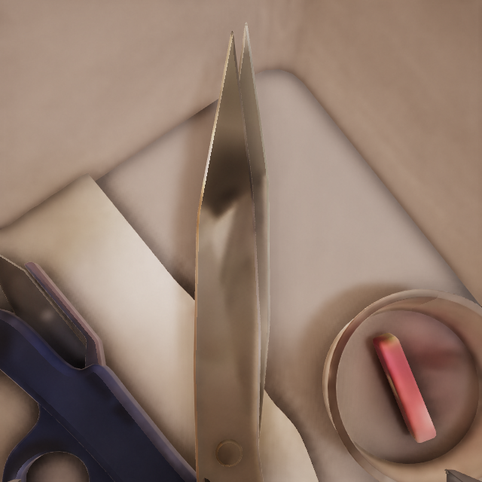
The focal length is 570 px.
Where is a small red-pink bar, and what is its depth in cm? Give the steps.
Pixel: (398, 371)
Edges: (382, 334), (426, 440)
Apparent size = sqrt((426 - 382)**2 + (440 - 334)**2) = 115 px
Actual size ~ 3.7 cm
Depth = focal length * actual size / apparent size = 570 * 3.7 / 115 = 18.3 cm
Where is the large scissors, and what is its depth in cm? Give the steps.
Pixel: (225, 351)
Edges: (195, 251), (269, 252)
Apparent size = sqrt((269 - 195)**2 + (252 - 251)**2) = 74 px
Actual size ~ 2.2 cm
Depth = focal length * actual size / apparent size = 570 * 2.2 / 74 = 16.9 cm
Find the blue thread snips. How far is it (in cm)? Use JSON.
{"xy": [118, 453], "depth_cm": 18.1}
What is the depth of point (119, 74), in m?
0.175
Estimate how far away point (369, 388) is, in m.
0.202
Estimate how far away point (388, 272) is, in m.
0.212
